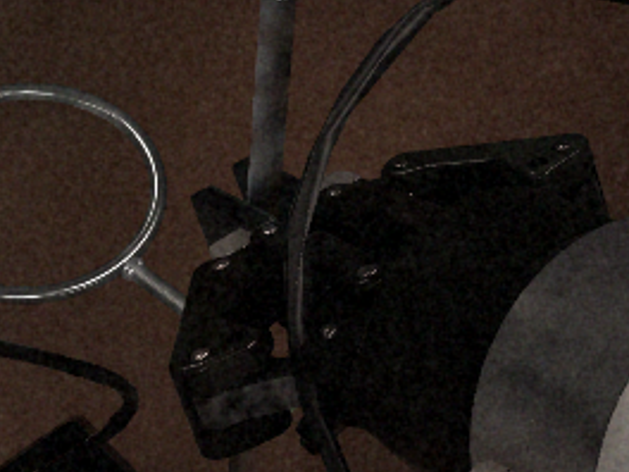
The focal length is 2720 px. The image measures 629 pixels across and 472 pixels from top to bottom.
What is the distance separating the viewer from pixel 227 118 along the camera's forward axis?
1304mm

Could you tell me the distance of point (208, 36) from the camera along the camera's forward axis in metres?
1.330

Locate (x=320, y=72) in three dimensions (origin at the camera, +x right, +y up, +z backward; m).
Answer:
(0.003, 0.079, -1.323)

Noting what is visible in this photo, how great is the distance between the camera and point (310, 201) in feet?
2.180

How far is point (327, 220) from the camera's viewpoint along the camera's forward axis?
0.722m

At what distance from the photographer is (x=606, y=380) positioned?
0.543 m

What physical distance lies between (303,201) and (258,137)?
4.9cm

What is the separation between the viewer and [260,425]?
66.6 cm

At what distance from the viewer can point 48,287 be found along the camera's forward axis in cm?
80.9

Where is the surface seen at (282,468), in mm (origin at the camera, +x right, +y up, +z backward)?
(-14, -103, -1205)

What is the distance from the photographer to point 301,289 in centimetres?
66.0

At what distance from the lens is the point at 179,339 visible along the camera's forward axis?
671 mm

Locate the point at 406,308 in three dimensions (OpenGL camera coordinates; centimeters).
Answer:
(2.1, -1.7, -62.1)
